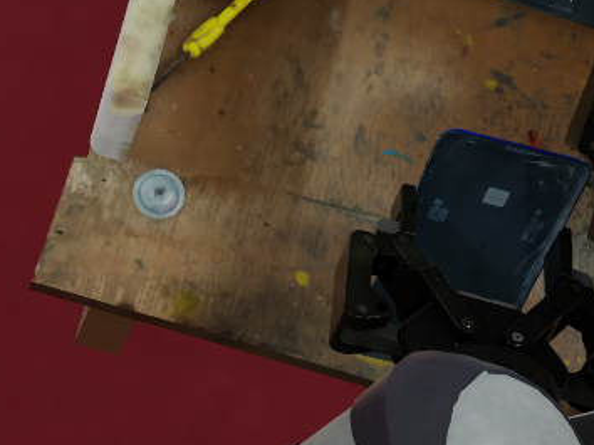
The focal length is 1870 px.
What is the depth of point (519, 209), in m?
0.945
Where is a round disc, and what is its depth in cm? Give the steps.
Pixel: (150, 195)
Endpoints: (132, 193), (184, 193)
Span in pixels = 184 - 132 = 52 px
Actual span ~ 3.0 cm
Depth = focal length * actual span / span in pixels = 1870 * 3.0 / 52 = 107.9 cm
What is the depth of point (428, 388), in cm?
65.0
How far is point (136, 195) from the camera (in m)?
1.106
